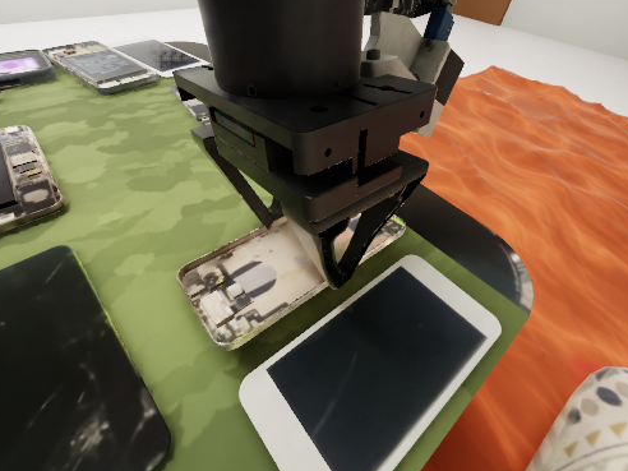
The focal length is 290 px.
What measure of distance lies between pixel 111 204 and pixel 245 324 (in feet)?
0.510

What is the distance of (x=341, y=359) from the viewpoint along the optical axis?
0.481 ft

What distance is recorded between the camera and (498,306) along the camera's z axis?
178 mm

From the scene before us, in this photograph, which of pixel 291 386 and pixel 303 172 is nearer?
pixel 303 172

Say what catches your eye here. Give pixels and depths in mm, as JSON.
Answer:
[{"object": "white-framed phone screen", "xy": [354, 405], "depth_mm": 133}, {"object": "empty gold phone housing", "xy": [268, 290], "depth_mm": 160}]

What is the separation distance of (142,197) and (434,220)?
23.2 cm

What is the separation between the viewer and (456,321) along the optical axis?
0.165 metres

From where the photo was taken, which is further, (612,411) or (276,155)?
(612,411)

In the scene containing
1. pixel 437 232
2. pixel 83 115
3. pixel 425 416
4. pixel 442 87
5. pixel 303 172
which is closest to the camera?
pixel 303 172

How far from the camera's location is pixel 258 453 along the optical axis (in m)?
0.123

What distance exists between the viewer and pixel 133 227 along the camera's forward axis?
0.668 ft

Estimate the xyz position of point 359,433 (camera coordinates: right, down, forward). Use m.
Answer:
(0.020, 0.088, 0.126)

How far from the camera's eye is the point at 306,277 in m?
0.165

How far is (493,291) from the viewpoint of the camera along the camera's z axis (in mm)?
185

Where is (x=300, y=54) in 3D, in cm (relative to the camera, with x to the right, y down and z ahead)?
(-0.4, -5.6, 8.8)

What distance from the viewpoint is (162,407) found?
0.434 ft

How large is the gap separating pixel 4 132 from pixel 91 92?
103 mm

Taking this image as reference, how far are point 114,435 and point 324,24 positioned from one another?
17.5 cm
